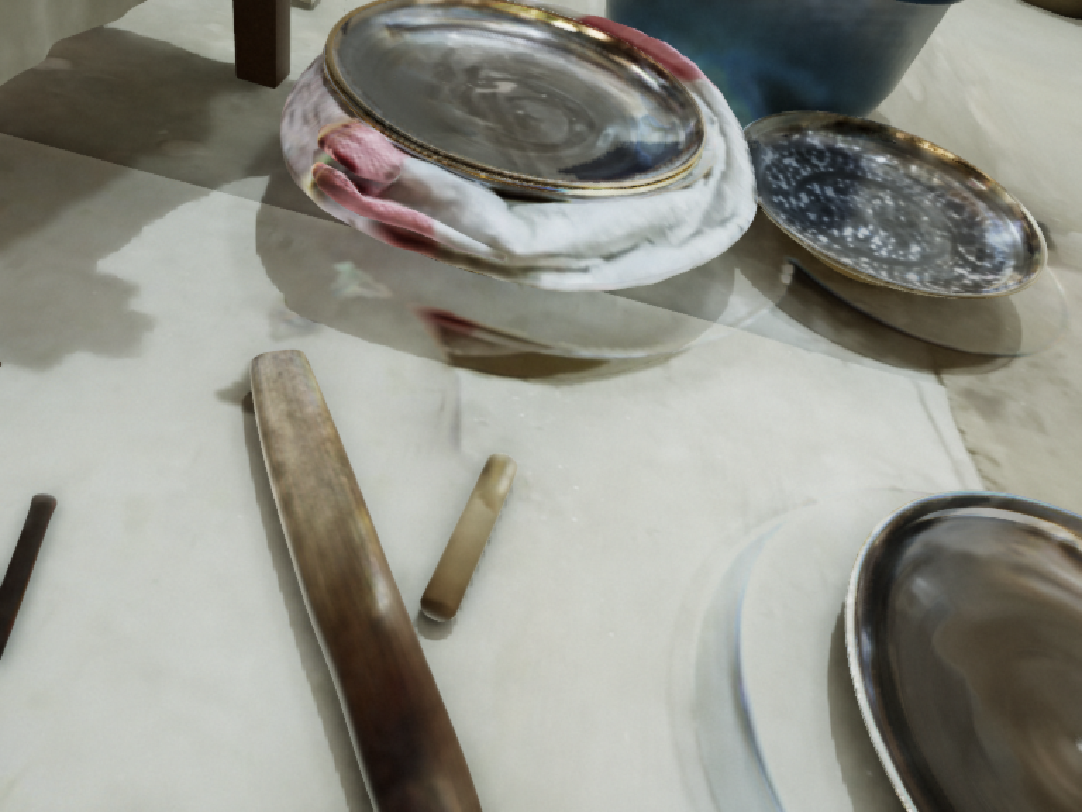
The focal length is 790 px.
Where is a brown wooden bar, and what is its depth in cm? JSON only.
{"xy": [338, 582], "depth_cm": 38.9}
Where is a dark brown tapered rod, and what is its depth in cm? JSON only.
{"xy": [13, 581], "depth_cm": 37.7}
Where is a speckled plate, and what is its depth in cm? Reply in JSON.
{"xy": [816, 174], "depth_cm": 82.7}
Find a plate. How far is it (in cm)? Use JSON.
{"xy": [496, 181], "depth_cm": 55.3}
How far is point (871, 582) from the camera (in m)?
0.482
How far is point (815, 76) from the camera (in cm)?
84.1
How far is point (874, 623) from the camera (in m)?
0.468
